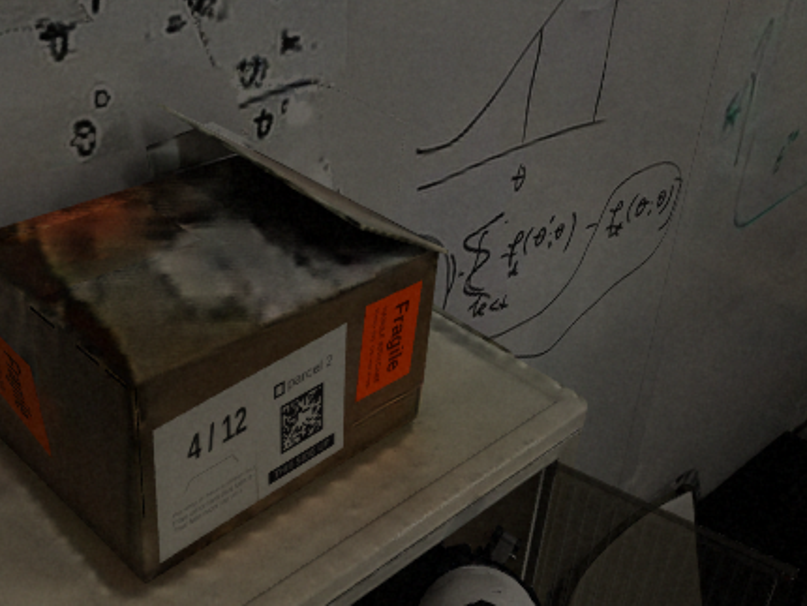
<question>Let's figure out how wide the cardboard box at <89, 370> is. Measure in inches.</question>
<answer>11.9</answer>
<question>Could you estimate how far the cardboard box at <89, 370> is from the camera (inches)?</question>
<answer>22.1</answer>
